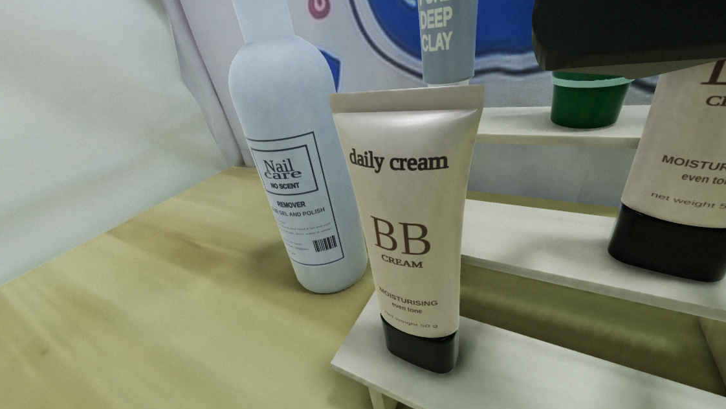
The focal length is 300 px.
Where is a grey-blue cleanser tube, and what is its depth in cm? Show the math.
Position in the image: (448, 29)
Edge pixels: (418, 13), (477, 13)
Size in pixels = 477 − 418 = 59 px
Physical size ≈ 3.0 cm
Distance from the camera = focal length × physical size / size in pixels = 300 × 3.0 / 59 = 15.3 cm
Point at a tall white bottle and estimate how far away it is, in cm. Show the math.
Position in the image: (315, 219)
Edge pixels: (272, 38), (323, 292)
Size in pixels = √((323 − 272)² + (292 − 38)²) = 259 px
Physical size ≈ 17.4 cm
Distance from the camera = focal length × physical size / size in pixels = 300 × 17.4 / 259 = 20.2 cm
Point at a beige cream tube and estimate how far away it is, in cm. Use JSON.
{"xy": [398, 190], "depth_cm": 8.9}
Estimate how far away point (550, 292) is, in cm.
20.9
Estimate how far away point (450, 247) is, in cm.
9.8
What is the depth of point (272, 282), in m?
0.259
